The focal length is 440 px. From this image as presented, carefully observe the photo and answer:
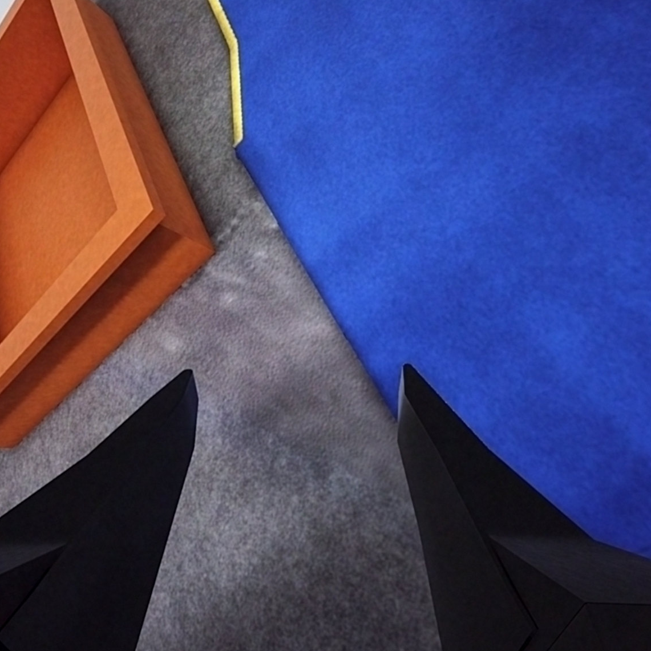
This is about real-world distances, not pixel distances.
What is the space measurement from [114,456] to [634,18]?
0.776 feet

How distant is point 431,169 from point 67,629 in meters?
0.207

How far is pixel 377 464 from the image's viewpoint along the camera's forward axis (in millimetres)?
195

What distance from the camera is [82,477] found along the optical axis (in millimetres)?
77

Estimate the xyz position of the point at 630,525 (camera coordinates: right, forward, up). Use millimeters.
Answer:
(99, 141, -65)

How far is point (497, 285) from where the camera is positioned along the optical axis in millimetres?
180

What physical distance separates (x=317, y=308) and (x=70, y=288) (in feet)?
0.456

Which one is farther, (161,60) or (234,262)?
(161,60)

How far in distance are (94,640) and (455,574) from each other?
0.063 m

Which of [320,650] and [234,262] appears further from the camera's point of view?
[234,262]

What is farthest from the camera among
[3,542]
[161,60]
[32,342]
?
[161,60]

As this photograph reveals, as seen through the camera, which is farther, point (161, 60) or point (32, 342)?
point (161, 60)

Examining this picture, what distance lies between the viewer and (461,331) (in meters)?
0.184

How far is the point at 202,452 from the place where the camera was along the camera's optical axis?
0.250m

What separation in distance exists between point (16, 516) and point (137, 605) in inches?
1.29

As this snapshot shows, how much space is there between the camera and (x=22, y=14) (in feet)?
1.283

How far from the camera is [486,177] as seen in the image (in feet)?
0.634

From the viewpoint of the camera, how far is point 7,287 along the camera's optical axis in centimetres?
41.7

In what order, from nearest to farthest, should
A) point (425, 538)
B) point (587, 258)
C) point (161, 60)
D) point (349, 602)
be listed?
point (425, 538)
point (587, 258)
point (349, 602)
point (161, 60)

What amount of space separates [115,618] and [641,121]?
0.727 feet

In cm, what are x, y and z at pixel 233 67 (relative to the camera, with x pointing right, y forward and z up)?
(-6.3, 30.5, 17.7)

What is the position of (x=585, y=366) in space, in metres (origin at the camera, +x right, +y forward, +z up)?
(0.094, 0.158, -0.015)

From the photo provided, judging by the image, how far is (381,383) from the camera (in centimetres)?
19.7
